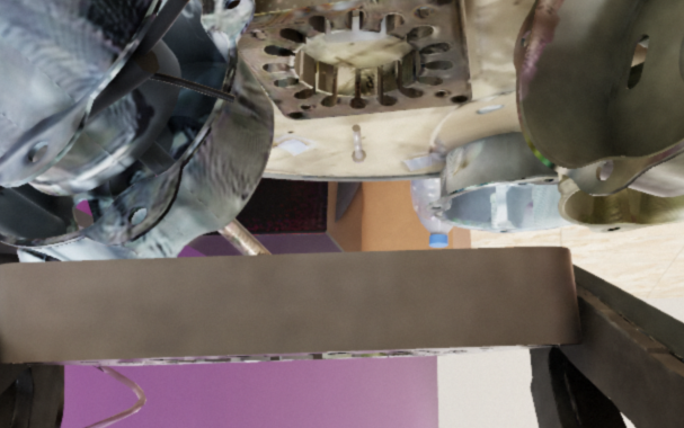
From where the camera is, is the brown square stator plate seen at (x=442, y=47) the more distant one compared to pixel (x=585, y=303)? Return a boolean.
True
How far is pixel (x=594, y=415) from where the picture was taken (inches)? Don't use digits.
Four inches
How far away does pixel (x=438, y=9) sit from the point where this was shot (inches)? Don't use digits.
Seven inches
